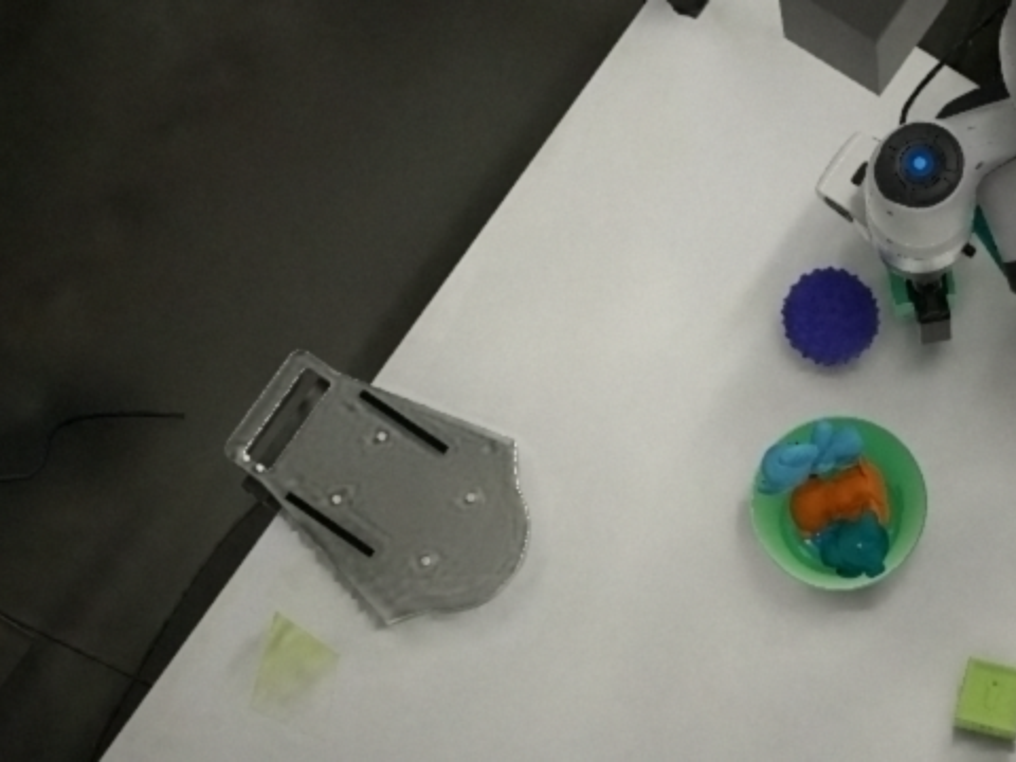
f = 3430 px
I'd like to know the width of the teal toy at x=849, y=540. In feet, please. roughly 0.2 ft
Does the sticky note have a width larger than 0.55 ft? nope
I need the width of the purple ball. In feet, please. roughly 0.3 ft
